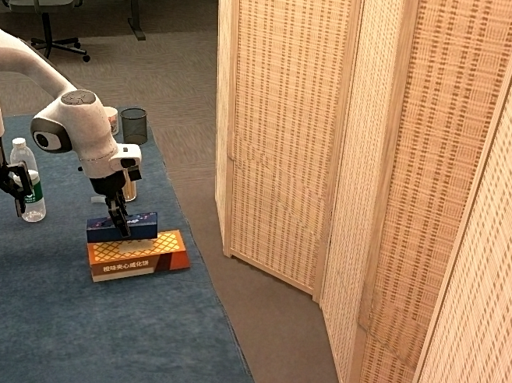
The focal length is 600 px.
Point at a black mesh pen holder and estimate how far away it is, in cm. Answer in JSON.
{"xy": [132, 122], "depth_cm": 195.0}
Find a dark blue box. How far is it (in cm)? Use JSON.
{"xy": [100, 230], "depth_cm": 137.7}
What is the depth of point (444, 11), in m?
1.304
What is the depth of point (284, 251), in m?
2.471
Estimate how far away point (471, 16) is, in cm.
127.7
